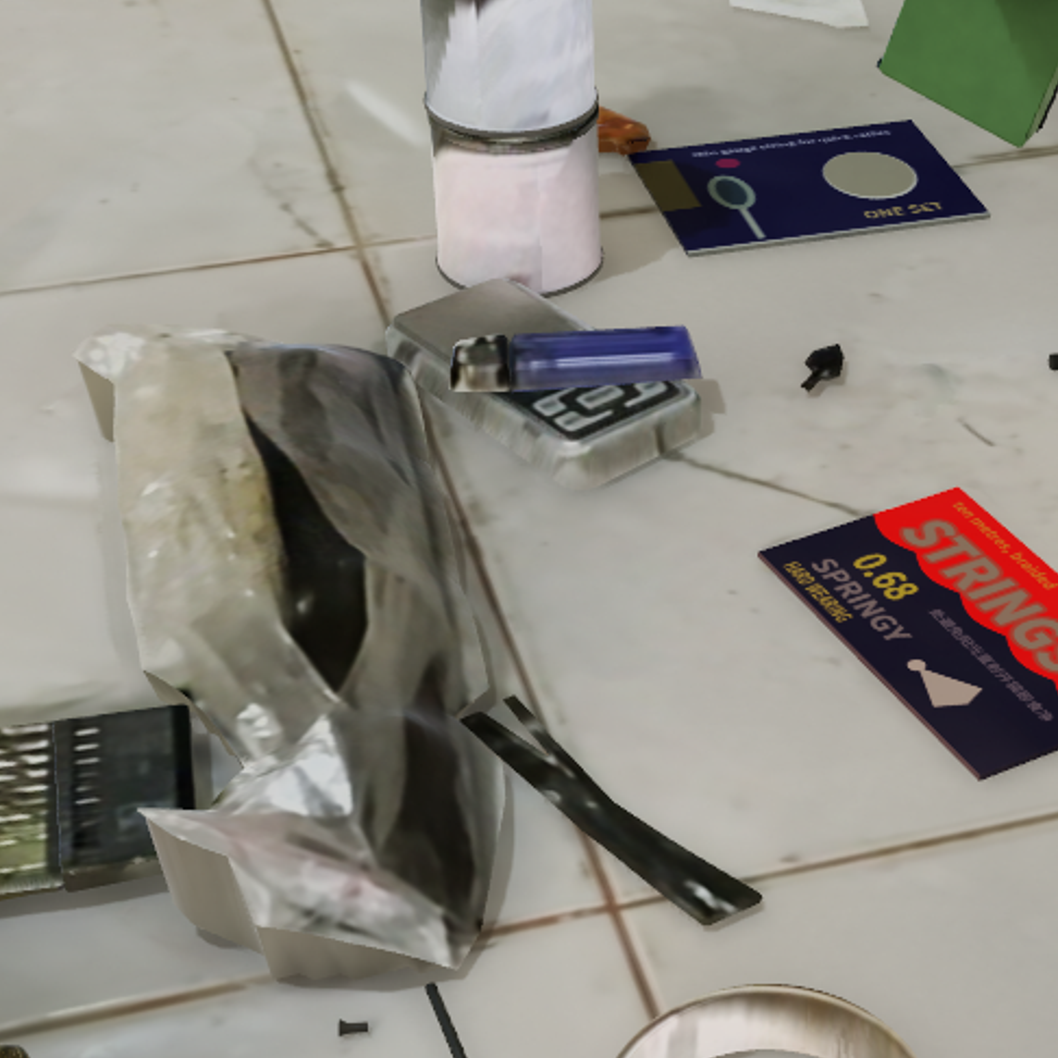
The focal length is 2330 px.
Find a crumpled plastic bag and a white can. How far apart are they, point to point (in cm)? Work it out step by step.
Crumpled plastic bag: pixel (334, 519), depth ≈ 73.2 cm
White can: pixel (534, 192), depth ≈ 88.6 cm
Gap across the image ≈ 14.0 cm
Depth gap = 88.6 - 73.2 = 15.4 cm
Distance = √(gap across the image² + depth gap²) = √(14.0² + 15.4²) = 20.8 cm
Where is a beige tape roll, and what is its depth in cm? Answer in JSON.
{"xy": [649, 1048], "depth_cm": 58.2}
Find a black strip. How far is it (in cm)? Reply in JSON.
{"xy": [721, 893], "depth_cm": 64.8}
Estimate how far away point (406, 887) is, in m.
0.624
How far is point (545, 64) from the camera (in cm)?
86.2
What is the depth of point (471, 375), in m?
0.819
